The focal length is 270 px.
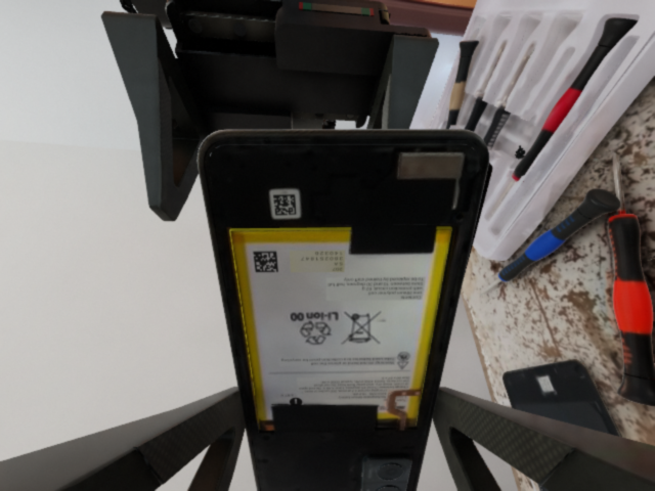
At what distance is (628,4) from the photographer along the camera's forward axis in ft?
0.435

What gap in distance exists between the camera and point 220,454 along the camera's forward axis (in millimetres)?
83

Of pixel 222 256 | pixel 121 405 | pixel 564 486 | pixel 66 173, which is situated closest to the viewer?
pixel 564 486

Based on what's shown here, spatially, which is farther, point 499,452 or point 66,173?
point 66,173

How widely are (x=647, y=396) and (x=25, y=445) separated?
2.538ft

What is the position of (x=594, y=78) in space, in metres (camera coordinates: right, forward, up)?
(0.146, 0.146, 0.091)

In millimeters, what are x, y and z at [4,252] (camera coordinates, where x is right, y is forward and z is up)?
(-739, 614, -15)

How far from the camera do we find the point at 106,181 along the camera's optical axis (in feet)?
2.467

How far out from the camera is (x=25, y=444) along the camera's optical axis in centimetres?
44.8

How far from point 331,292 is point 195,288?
0.628m

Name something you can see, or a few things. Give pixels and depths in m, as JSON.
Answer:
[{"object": "black phone", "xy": [387, 256], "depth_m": 0.074}, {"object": "red black screwdriver", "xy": [616, 24], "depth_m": 0.137}]

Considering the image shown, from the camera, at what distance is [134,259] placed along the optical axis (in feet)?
2.103

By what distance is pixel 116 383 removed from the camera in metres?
0.507

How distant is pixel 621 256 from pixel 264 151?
7.23 inches

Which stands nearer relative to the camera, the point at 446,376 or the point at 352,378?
the point at 352,378

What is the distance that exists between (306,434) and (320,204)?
0.294 ft

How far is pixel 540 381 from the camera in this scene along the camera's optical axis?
18.6cm

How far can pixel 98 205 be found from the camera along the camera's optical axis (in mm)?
709
